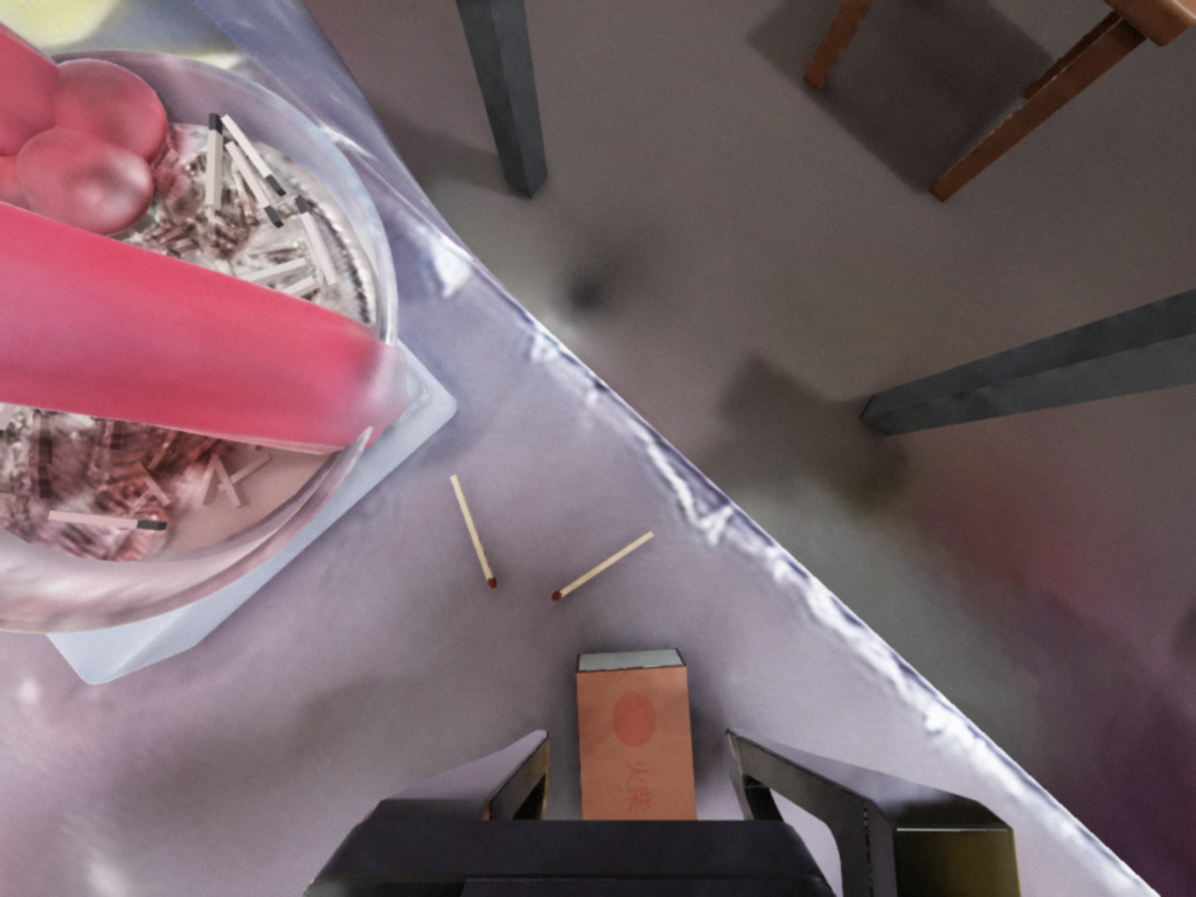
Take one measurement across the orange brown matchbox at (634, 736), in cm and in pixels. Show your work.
Actual size ≈ 3.5 cm
Edges: (578, 739), (691, 733)
Apparent size = √((691 − 578)² + (739 − 733)²) = 113 px
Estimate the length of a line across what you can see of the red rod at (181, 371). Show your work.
Actual size ≈ 2.5 cm
Edges: (164, 427), (214, 269)
Apparent size = √((214 − 164)² + (427 − 269)²) = 166 px
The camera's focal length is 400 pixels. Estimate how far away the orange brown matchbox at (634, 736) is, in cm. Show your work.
Depth = focal length × actual size / apparent size = 400 × 3.5 / 113 = 12.4 cm
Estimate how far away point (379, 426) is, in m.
0.098
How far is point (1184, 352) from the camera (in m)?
0.264
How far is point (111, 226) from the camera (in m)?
0.101
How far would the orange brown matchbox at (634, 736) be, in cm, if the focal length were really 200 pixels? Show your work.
Depth = focal length × actual size / apparent size = 200 × 3.5 / 113 = 6.2 cm
